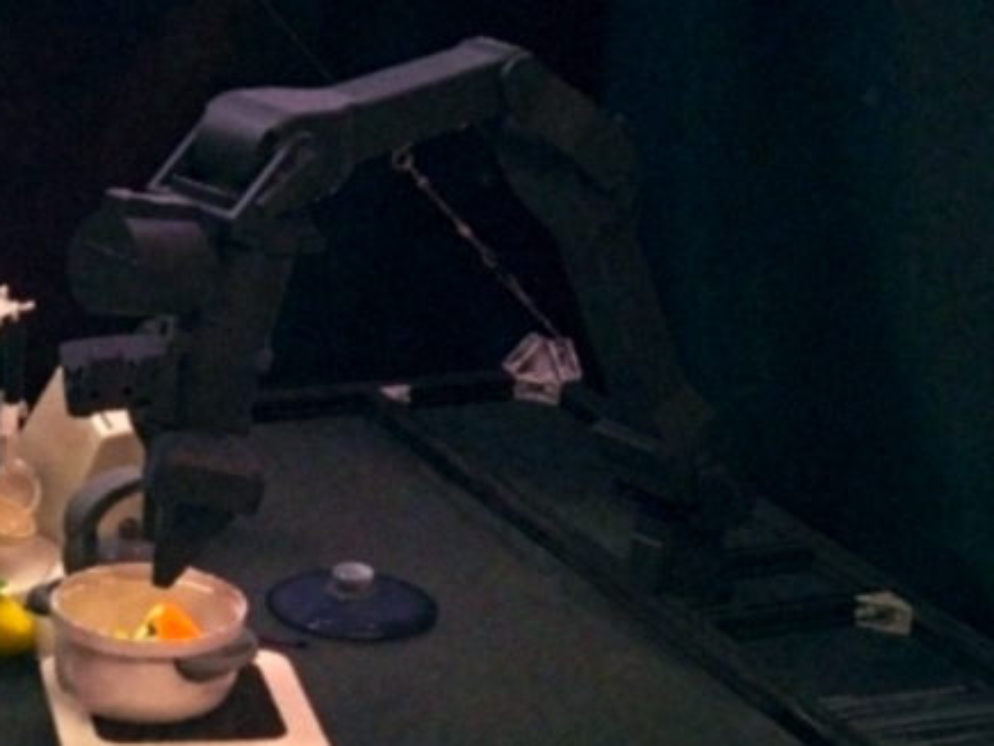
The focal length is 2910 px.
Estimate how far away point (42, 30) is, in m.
2.146
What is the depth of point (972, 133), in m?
2.050
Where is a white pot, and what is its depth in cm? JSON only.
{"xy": [167, 680], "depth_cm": 167.7}
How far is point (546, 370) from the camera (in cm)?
240.9
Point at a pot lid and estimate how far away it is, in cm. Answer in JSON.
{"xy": [345, 603], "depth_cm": 193.8}
